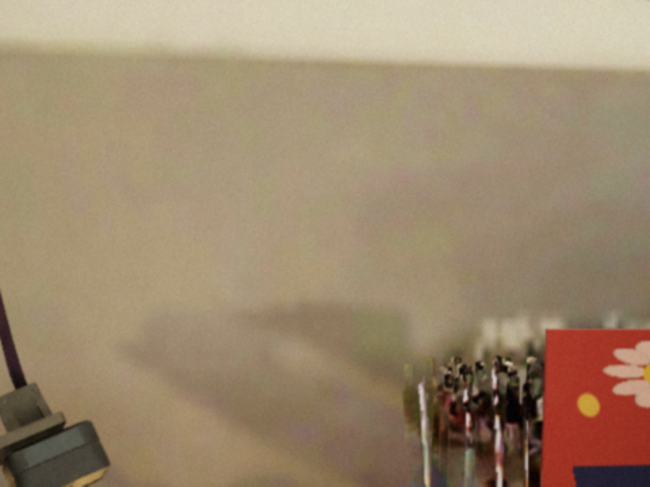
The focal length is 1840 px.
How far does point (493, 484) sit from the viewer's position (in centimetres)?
91.6

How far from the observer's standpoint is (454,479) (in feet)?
2.992

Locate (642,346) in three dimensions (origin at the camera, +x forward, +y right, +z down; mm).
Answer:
(891, 155, 50)

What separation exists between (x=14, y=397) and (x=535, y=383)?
25.6 centimetres

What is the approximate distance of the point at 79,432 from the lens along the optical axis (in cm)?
81.5

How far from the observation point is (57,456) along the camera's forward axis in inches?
31.89

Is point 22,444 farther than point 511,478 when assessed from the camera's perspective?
No

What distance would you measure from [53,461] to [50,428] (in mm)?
16

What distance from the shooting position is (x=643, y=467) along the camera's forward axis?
897 mm

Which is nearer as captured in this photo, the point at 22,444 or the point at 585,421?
the point at 22,444

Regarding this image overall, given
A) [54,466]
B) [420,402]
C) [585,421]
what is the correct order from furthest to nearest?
[420,402], [585,421], [54,466]

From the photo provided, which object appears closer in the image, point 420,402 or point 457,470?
point 457,470

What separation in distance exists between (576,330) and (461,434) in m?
0.080

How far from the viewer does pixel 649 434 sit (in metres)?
0.896

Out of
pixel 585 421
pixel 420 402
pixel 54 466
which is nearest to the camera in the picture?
pixel 54 466

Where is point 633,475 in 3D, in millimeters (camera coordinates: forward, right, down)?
(896, 151, 114)

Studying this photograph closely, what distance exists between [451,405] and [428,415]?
6.0 cm

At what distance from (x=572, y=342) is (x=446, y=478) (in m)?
0.101

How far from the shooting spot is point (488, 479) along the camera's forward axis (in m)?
0.915

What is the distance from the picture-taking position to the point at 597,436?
2.922ft

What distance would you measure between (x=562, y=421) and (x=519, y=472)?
49 millimetres

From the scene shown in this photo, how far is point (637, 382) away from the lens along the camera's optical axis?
0.892m

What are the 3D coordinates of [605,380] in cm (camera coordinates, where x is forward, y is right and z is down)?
(88.9, 13.6, 6.7)
